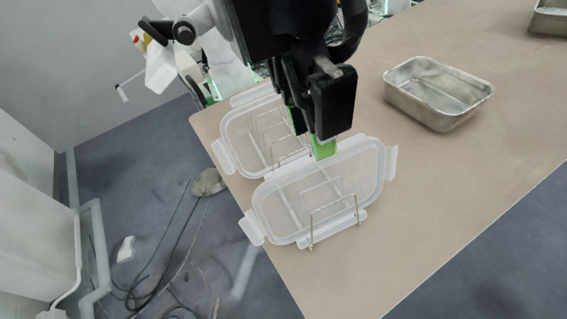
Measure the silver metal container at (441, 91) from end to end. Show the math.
Physical span ≈ 19.4 cm
Endpoints: (384, 73), (476, 112)
Span in the image = √((476 - 384)² + (112 - 73)²) = 100 px
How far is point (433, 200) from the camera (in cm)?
40.8
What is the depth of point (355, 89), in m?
0.172
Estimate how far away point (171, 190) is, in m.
1.712
